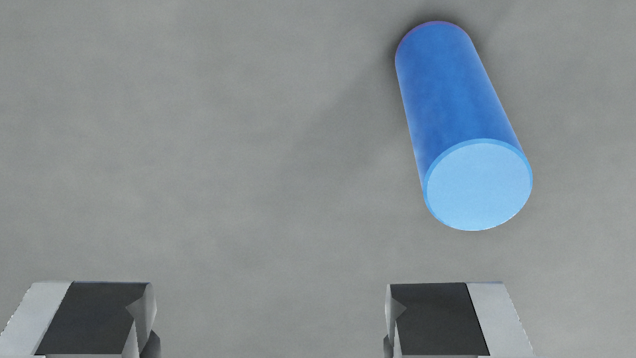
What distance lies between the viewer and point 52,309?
0.09m

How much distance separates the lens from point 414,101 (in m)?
0.13

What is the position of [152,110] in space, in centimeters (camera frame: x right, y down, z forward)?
(-3.5, -1.5, 16.2)

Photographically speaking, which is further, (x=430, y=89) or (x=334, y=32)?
(x=334, y=32)

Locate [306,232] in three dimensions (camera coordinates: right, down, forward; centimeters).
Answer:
(-0.3, 1.3, 17.9)

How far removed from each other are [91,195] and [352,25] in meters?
0.07

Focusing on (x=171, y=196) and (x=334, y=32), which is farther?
(x=171, y=196)

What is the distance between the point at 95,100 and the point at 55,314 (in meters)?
0.08

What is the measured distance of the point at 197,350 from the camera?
198 mm

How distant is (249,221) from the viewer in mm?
177

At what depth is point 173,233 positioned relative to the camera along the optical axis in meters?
0.18

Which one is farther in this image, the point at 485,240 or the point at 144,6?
the point at 485,240

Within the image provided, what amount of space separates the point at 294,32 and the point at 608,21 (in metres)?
0.06

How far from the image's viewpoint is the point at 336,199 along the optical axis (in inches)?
6.85

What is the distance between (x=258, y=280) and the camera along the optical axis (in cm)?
18.6

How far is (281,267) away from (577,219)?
71 millimetres

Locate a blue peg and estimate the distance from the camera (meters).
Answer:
[491,161], 0.110 meters

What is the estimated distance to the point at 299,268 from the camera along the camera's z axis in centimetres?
18.4
